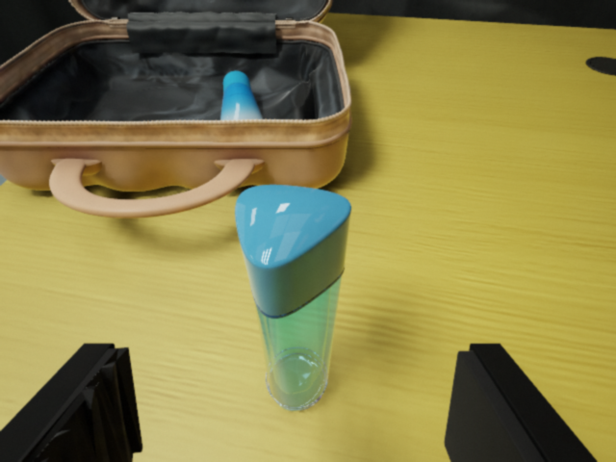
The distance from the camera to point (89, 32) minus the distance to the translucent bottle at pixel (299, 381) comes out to 25.1 centimetres.
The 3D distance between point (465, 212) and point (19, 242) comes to 36.0 centimetres.
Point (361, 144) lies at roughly 39.3 centimetres from the camera.
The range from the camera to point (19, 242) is 30.2 centimetres.
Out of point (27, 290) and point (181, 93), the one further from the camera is point (181, 93).
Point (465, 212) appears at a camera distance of 32.4 centimetres.
